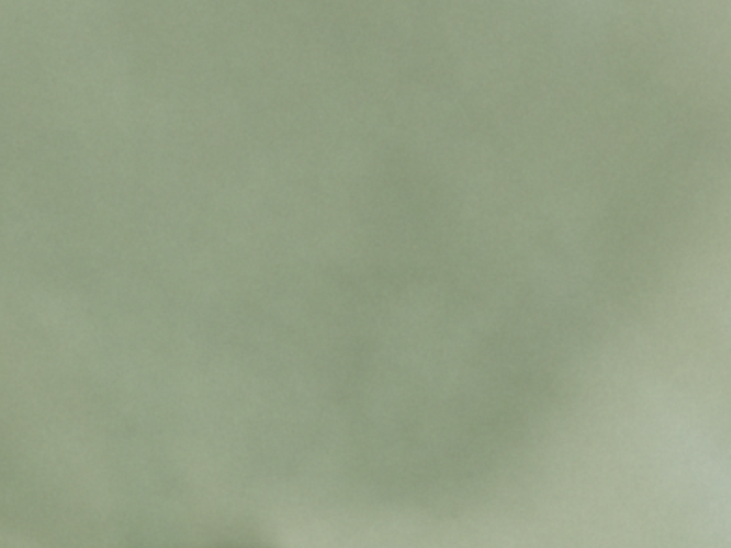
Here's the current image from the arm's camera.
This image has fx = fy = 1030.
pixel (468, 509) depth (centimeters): 11.0
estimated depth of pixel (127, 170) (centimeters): 8.2
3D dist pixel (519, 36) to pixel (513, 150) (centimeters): 0.9
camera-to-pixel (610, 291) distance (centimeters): 9.1
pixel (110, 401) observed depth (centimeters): 9.8
